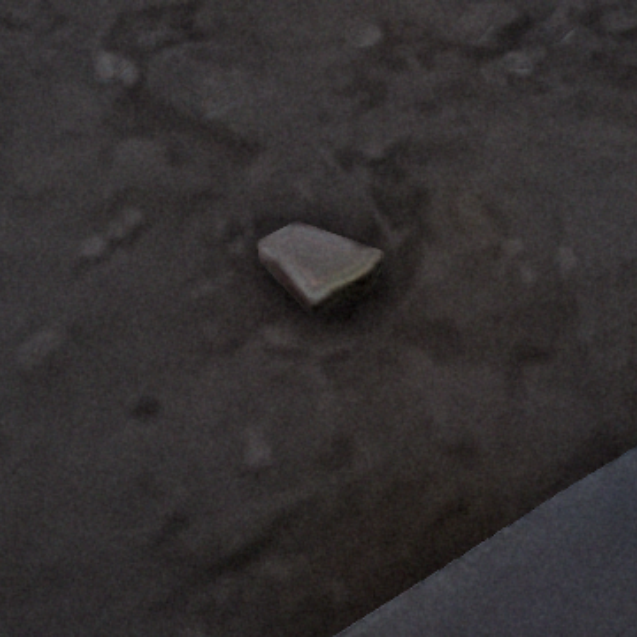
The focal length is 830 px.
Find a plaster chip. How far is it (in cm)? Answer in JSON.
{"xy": [349, 278], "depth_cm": 20.4}
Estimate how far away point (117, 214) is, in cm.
22.7
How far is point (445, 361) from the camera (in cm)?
20.3
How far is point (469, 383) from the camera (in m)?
0.20
